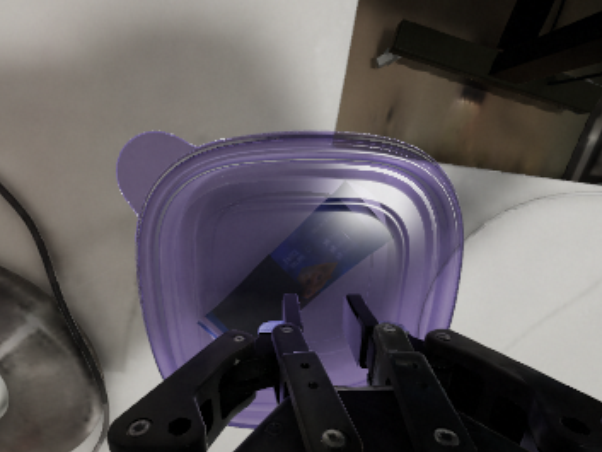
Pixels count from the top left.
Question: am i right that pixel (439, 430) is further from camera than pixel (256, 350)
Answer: no

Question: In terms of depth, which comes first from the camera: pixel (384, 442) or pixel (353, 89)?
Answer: pixel (384, 442)

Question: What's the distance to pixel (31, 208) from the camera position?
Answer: 0.194 m

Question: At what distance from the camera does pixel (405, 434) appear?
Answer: 0.072 m

